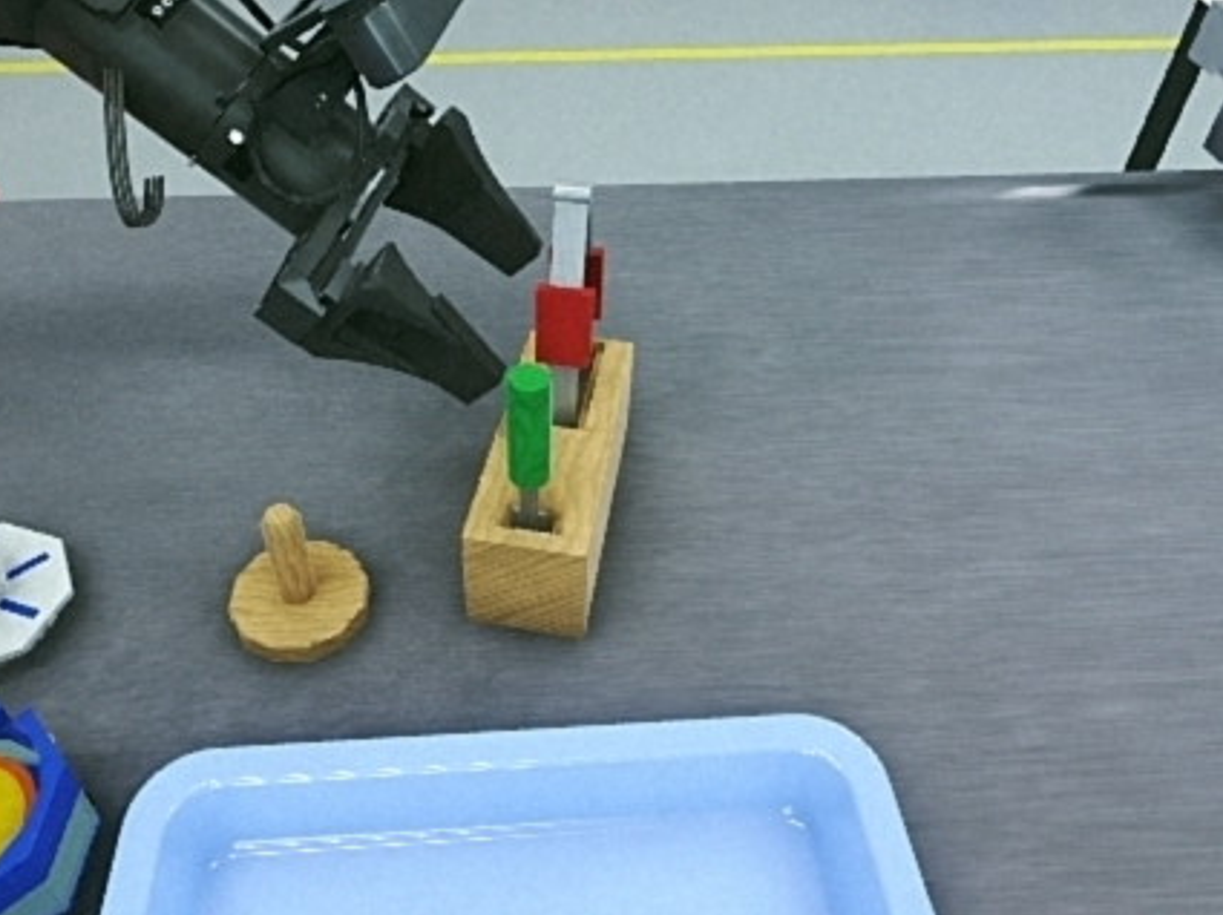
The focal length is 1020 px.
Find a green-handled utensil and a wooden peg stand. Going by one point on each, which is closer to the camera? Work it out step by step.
Green-handled utensil: at (530, 398), depth ≈ 36.6 cm
Wooden peg stand: at (297, 599), depth ≈ 43.7 cm
Depths: 36.6 < 43.7
Closer to the camera: green-handled utensil
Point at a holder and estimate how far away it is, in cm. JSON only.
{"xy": [579, 510], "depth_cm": 42.1}
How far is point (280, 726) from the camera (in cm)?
41.1
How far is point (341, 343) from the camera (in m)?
0.398
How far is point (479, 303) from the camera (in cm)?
61.9
